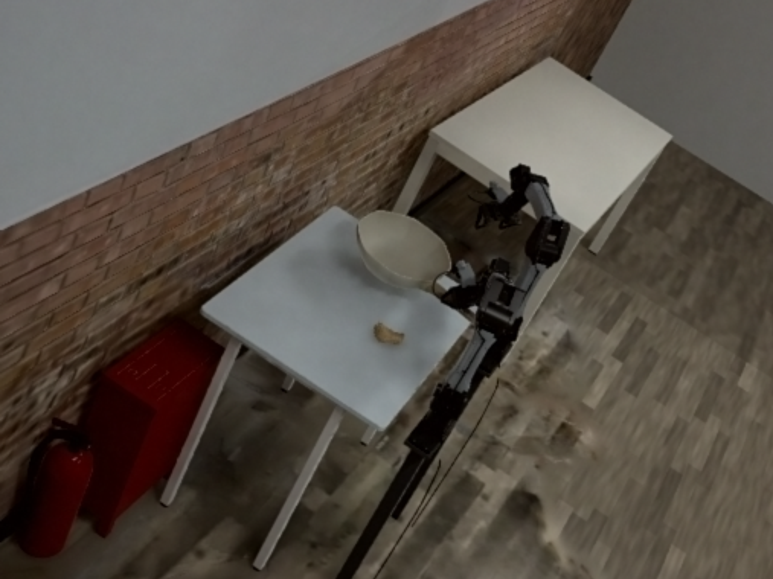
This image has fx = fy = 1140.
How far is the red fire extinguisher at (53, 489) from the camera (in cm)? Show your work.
Physical size ~ 15.1 cm
Edges: (27, 480), (82, 501)
Size in pixels = sqrt((82 - 27)**2 + (501 - 480)**2) = 59 px
Depth = focal length * physical size / size in pixels = 1140 * 15.1 / 59 = 291.8 cm
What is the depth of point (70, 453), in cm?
297.0
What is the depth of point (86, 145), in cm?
200.3
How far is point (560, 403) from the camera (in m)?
4.77
